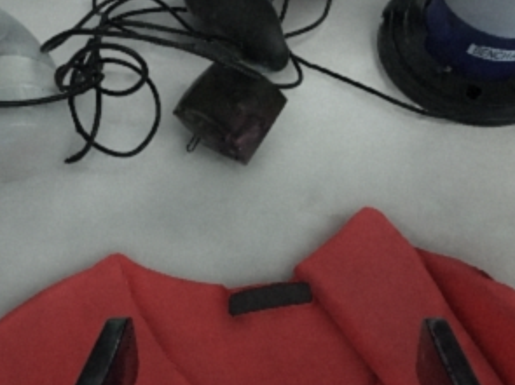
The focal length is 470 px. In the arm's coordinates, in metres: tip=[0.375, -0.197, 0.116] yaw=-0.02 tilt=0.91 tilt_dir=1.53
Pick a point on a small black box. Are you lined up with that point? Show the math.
Small black box: at (247, 114)
Spot straight below the gripper: (266, 364)
Offset right in the picture ≈ -0.014 m
Offset up in the picture ≈ 0.151 m
Picture right, in the arm's axes = (cos(yaw), sin(yaw)) = (cos(-0.02), sin(-0.02)) = (1.000, -0.020)
Picture up, in the arm's axes = (-sin(yaw), cos(yaw)) = (0.020, 1.000)
Move = offset right × picture right + offset up × picture up = -0.014 × (1.000, -0.020) + 0.151 × (0.020, 1.000) = (-0.011, 0.151) m
Target = tip + move = (0.375, -0.197) + (-0.011, 0.151) = (0.364, -0.046) m
Length of the move = √((-0.011)² + 0.151²) = 0.151 m
Lined up (within 0.02 m)? 0.151 ≥ 0.02, so no
